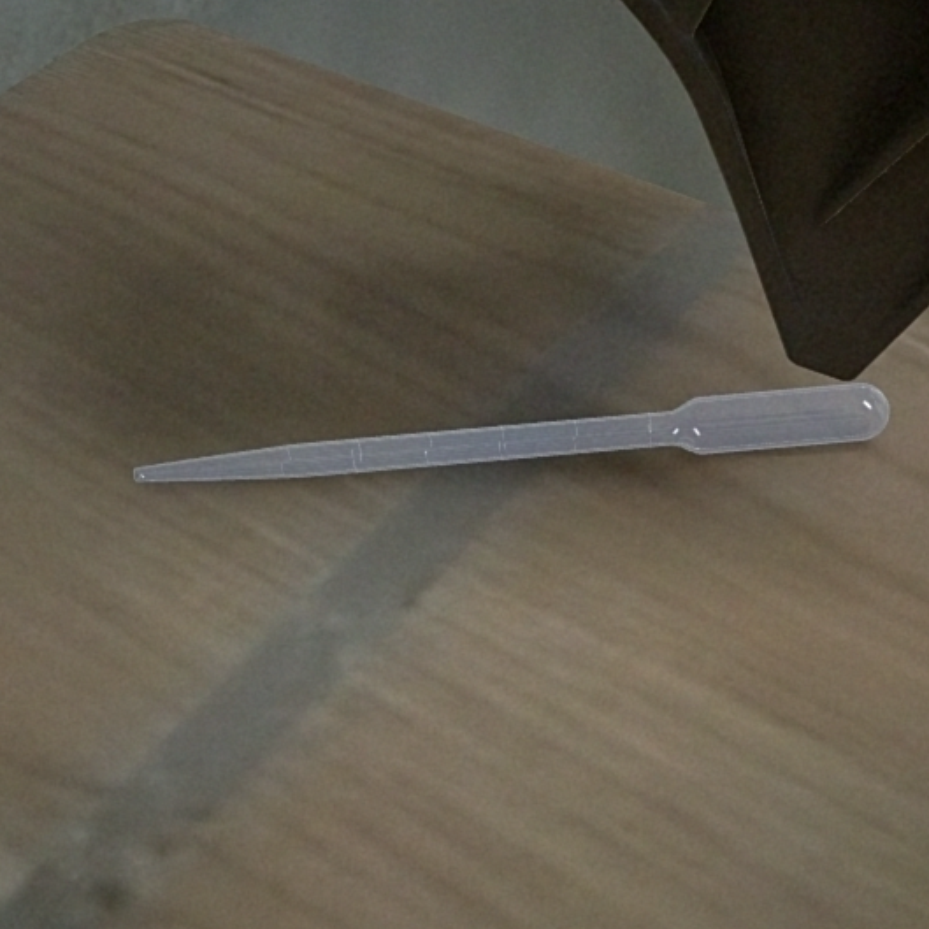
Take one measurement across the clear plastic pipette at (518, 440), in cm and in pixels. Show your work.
Actual size ≈ 15.4 cm
Edge pixels: (133, 474), (888, 409)
Size in pixels = √((888 - 133)² + (474 - 409)²) = 758 px
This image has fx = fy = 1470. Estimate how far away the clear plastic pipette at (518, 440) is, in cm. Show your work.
Depth = focal length × actual size / size in pixels = 1470 × 15.4 / 758 = 29.9 cm
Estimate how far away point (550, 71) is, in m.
0.656
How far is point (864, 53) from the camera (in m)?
0.193
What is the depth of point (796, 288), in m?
0.226
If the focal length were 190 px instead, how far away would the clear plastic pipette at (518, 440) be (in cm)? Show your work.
Depth = focal length × actual size / size in pixels = 190 × 15.4 / 758 = 3.9 cm
